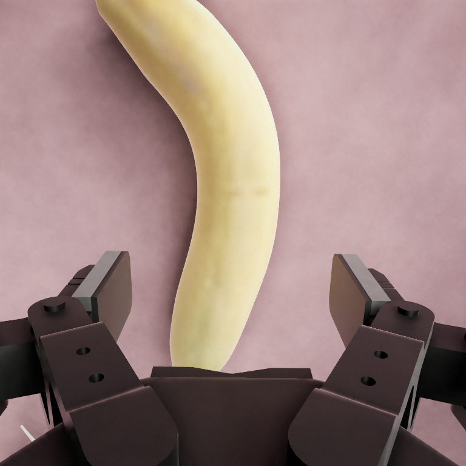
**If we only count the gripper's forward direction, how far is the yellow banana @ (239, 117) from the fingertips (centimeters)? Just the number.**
4.0

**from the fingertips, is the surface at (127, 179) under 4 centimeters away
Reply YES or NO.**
NO

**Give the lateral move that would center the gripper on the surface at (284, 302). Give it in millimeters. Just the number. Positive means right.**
29

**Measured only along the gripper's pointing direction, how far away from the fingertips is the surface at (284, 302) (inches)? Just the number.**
3.1

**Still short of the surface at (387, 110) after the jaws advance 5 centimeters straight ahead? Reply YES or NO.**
YES

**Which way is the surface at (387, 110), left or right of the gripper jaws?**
right

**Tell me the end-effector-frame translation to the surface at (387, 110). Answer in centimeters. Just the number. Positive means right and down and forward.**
7.3, -5.1, 7.7

